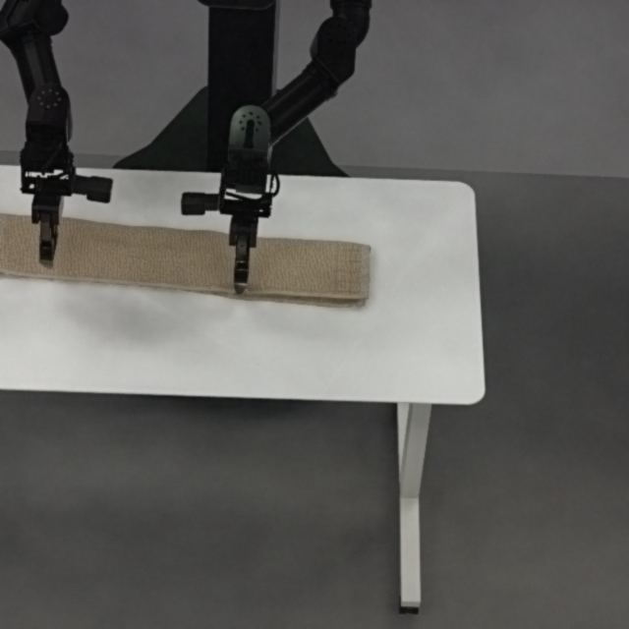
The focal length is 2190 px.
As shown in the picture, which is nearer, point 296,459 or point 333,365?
point 333,365

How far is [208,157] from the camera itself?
5237mm

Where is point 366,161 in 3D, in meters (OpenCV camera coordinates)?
(0.136, -0.403, 5.791)

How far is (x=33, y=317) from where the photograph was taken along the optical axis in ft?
14.372

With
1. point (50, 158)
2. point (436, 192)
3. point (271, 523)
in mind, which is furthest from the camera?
point (271, 523)

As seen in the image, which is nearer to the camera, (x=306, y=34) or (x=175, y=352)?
(x=175, y=352)

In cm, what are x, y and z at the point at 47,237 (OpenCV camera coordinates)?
(-52.5, -15.2, 431.5)

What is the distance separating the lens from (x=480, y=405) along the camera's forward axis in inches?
208.61

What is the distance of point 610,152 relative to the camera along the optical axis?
19.219ft

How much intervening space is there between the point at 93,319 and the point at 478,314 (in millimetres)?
774

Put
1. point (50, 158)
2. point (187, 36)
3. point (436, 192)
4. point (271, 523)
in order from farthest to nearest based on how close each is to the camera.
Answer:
point (187, 36) → point (271, 523) → point (436, 192) → point (50, 158)

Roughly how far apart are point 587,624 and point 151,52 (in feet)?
6.796

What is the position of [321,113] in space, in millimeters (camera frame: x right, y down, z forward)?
(20, -540, 5895)

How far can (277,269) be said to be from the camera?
4.475 m

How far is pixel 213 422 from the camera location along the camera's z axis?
5.226 m

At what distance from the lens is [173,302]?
442.3cm

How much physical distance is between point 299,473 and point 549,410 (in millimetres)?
640

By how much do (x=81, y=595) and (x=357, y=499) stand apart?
2.237ft

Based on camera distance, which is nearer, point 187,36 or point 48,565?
point 48,565

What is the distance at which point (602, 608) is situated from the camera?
4952mm

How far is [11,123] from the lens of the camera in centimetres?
581.2

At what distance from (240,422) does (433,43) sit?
1.418 metres

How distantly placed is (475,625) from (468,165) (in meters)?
1.410
